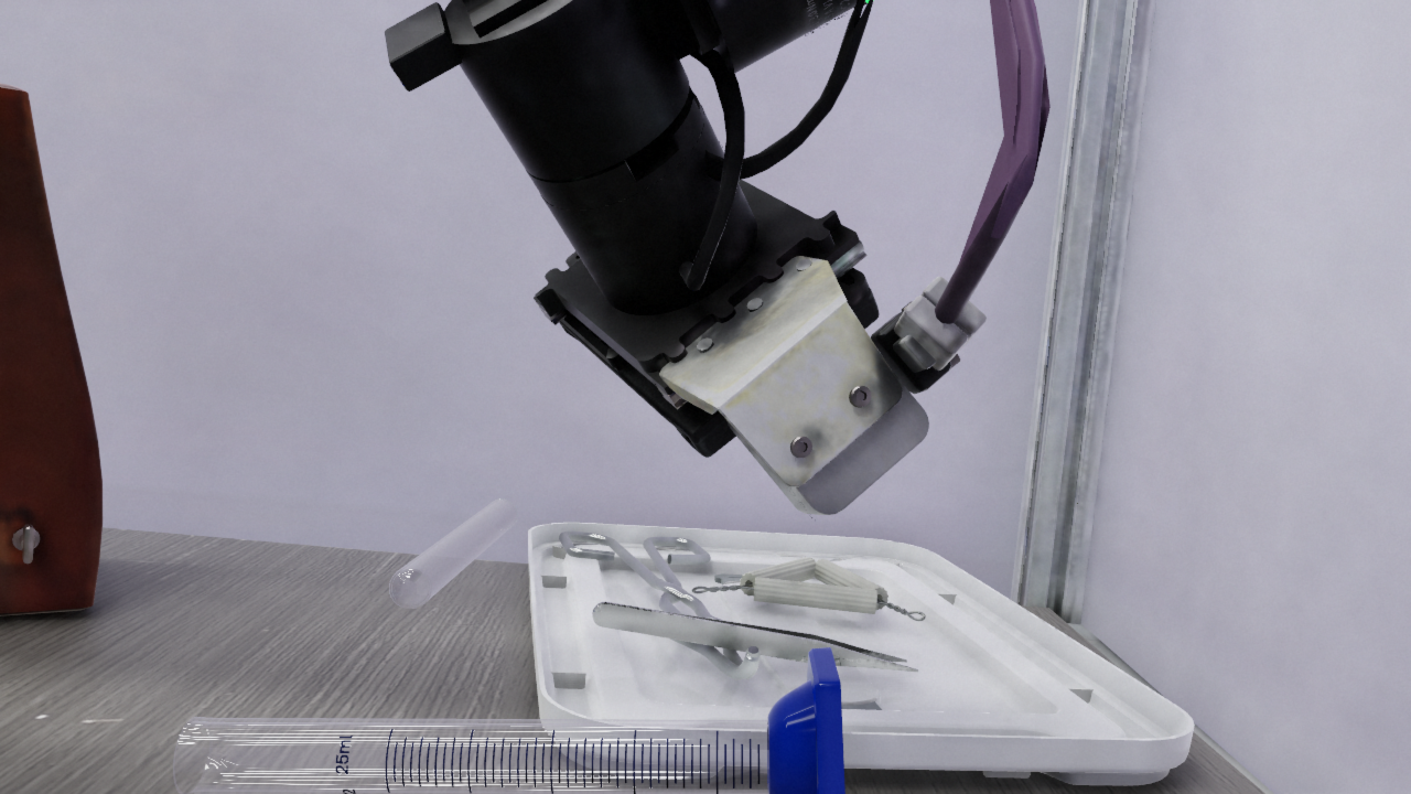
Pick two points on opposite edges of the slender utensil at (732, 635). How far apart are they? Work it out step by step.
Physical size ≈ 11.7 cm
Opposite edges: (591, 612), (900, 663)
Size in pixels = √((900 − 591)² + (663 − 612)²) = 313 px
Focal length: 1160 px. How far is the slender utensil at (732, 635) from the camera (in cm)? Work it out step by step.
Depth = focal length × physical size / size in pixels = 1160 × 11.7 / 313 = 43.4 cm
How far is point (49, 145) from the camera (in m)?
0.666
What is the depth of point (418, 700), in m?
0.390
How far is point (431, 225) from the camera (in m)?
0.672
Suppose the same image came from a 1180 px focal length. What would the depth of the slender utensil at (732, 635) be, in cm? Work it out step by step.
Depth = focal length × physical size / size in pixels = 1180 × 11.7 / 313 = 44.1 cm
